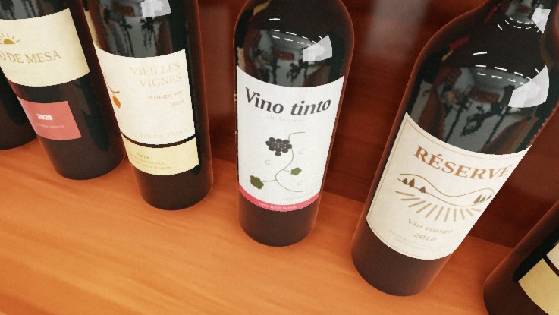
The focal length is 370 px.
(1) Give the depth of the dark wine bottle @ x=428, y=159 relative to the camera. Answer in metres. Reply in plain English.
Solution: From the viewpoint of this photo, the dark wine bottle @ x=428, y=159 is 0.206 m away.
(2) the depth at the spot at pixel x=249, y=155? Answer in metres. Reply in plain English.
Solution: The distance between the camera and the spot at pixel x=249, y=155 comes out to 0.261 m.
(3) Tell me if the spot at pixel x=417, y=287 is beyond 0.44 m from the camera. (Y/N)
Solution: N.
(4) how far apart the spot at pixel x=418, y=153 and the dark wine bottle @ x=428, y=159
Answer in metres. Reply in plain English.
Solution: Measured in 3D, the distance from the spot at pixel x=418, y=153 to the dark wine bottle @ x=428, y=159 is 0.007 m.
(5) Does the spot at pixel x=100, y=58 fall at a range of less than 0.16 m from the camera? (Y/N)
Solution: N.
